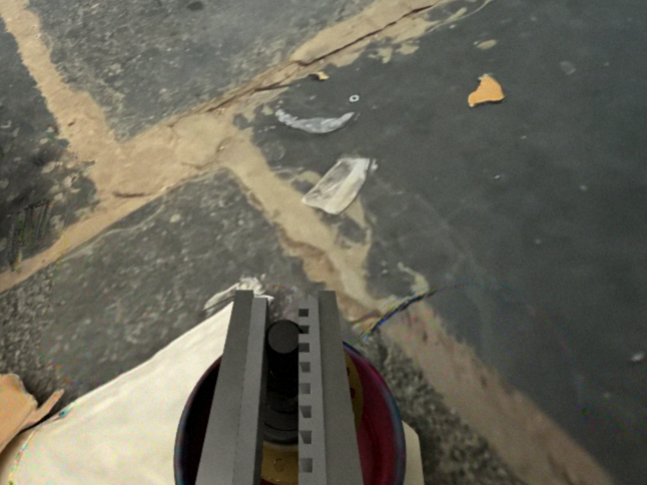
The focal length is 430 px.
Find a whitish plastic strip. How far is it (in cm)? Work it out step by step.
Location: (321, 122)
Opposite edges: (278, 119), (345, 123)
Size in the image = √((345 - 278)² + (123 - 119)²) = 67 px
Actual size ≈ 6.4 cm
Depth = focal length · actual size / size in the image = 430 · 6.4 / 67 = 41.1 cm
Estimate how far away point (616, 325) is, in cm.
28.1
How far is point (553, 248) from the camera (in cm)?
31.6
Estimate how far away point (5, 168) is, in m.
0.43
